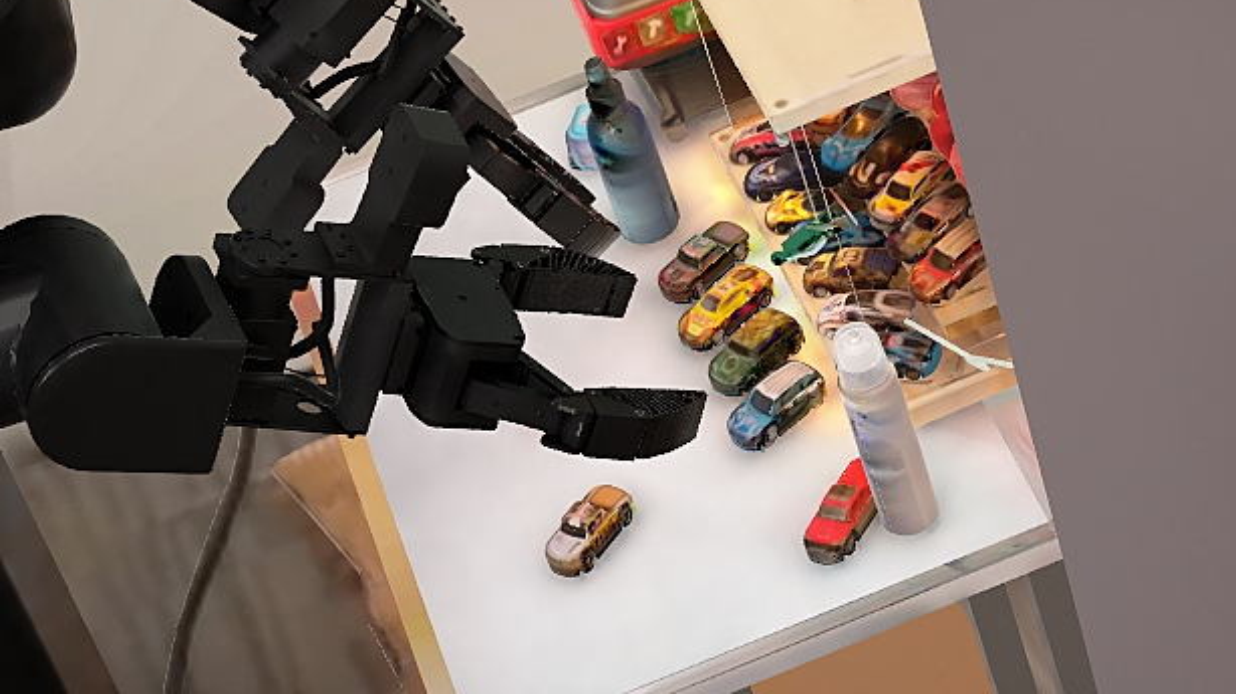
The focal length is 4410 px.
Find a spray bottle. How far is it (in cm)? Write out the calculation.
Location: (904, 513)
Endpoints: (861, 460), (917, 442)
Apparent span = √((917 − 861)² + (460 − 442)²) = 59 px
True span ≈ 3.3 cm
Depth = focal length × true span ÷ apparent span = 4410 × 3.3 ÷ 59 = 246.7 cm
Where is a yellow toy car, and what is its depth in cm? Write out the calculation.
Location: (737, 302)
Endpoints: (682, 343), (766, 273)
Apparent span = √((766 − 682)² + (343 − 273)²) = 109 px
True span ≈ 6.8 cm
Depth = focal length × true span ÷ apparent span = 4410 × 6.8 ÷ 109 = 275.1 cm
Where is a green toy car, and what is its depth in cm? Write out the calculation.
Location: (765, 342)
Endpoints: (712, 386), (795, 318)
Apparent span = √((795 − 712)² + (386 − 318)²) = 107 px
True span ≈ 6.5 cm
Depth = focal length × true span ÷ apparent span = 4410 × 6.5 ÷ 107 = 267.9 cm
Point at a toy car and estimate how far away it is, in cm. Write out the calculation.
Location: (798, 397)
Endpoints: (731, 440), (817, 371)
Apparent span = √((817 − 731)² + (440 − 371)²) = 110 px
True span ≈ 6.6 cm
Depth = focal length × true span ÷ apparent span = 4410 × 6.6 ÷ 110 = 264.6 cm
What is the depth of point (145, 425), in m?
2.12
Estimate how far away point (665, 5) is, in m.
2.82
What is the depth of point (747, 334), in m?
2.68
